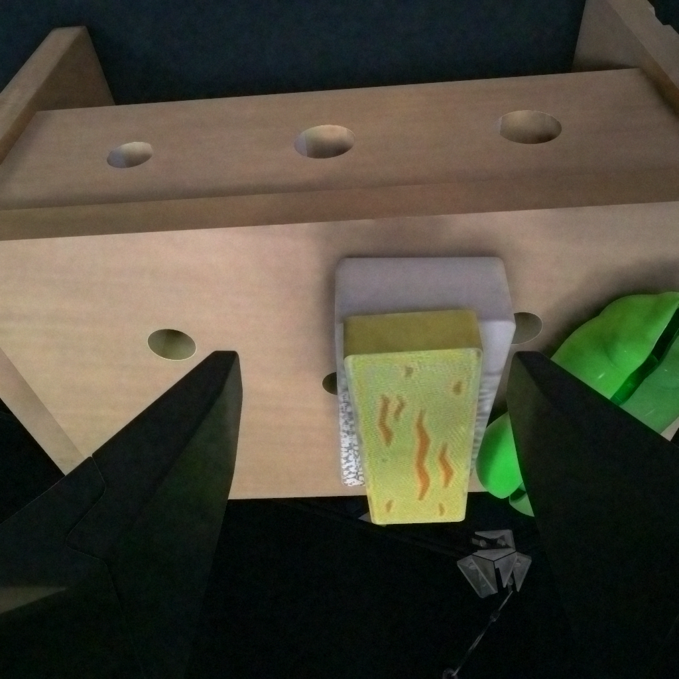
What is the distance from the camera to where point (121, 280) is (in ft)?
0.478

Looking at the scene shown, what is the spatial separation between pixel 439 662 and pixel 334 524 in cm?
13.3

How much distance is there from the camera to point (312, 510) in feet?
1.562

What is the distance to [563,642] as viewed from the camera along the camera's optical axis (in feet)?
1.591

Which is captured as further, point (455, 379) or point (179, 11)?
point (179, 11)

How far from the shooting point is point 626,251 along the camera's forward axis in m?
0.138

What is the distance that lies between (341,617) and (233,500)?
4.63 inches

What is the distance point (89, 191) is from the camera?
15.5cm

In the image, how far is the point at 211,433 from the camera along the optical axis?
0.087 m

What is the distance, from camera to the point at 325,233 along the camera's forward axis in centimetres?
13.4

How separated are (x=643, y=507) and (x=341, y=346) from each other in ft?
0.242

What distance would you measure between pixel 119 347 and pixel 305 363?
0.050 meters

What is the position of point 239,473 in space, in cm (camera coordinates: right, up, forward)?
(-3.5, -4.8, 21.5)

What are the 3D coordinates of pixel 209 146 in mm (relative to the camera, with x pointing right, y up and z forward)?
(-35, 52, 166)

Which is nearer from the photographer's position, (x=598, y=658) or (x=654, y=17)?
(x=598, y=658)

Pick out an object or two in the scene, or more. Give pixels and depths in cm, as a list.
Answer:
- yellow sushi topping [412,391]: 12.4 cm

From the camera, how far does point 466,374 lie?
0.120 m

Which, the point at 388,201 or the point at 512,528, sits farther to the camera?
the point at 512,528
